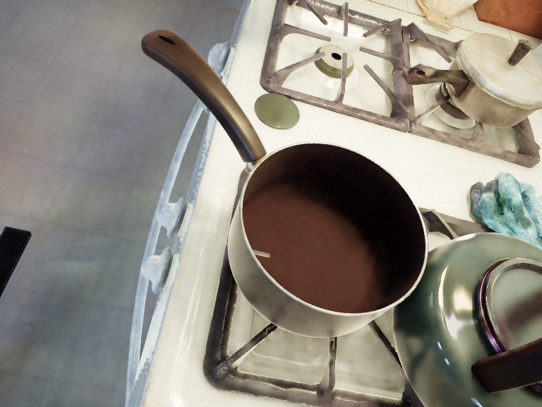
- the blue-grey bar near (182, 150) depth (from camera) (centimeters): 74.2
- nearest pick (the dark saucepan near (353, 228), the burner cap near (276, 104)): dark saucepan
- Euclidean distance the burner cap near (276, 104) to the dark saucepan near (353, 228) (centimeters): 21.9
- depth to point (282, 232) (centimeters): 48.7
